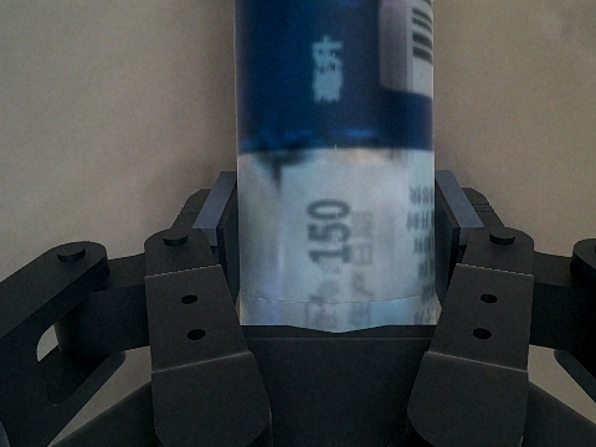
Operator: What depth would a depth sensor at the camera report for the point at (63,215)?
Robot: 180 millimeters.
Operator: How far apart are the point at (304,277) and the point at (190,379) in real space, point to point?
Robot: 55 millimeters.
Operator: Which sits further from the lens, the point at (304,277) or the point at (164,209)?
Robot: The point at (164,209).
